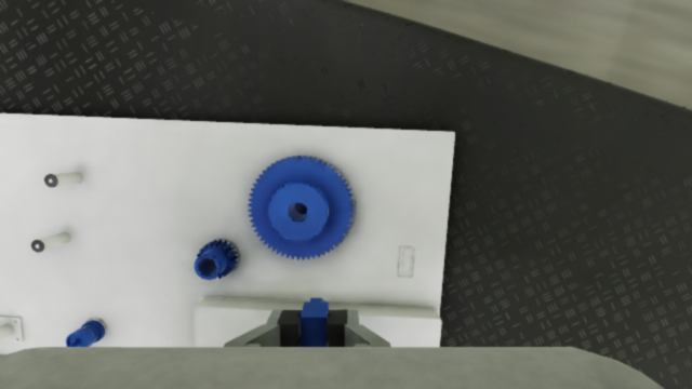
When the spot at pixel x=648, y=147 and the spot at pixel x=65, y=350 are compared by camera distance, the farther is the spot at pixel x=648, y=147.
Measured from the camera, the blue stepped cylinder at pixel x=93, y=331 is 8.4 inches away.
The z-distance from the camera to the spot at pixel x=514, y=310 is 8.6 inches.
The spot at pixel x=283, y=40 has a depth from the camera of 7.8 inches.
